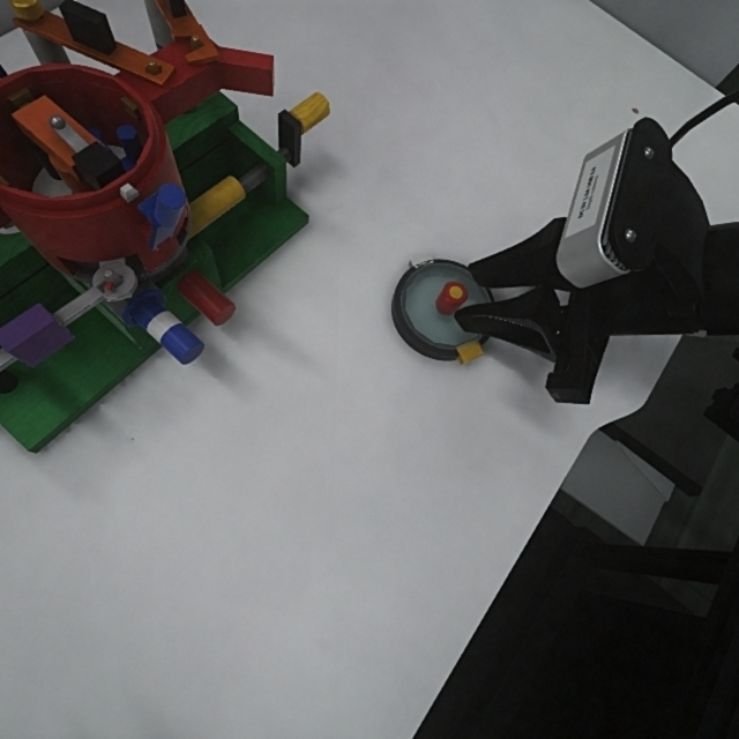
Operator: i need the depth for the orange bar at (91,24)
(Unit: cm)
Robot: Looks like 20 cm.
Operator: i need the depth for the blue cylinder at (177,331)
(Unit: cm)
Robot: Looks like 25 cm.
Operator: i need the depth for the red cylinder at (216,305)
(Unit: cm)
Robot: Looks like 28 cm.
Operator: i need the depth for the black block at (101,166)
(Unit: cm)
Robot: Looks like 19 cm.
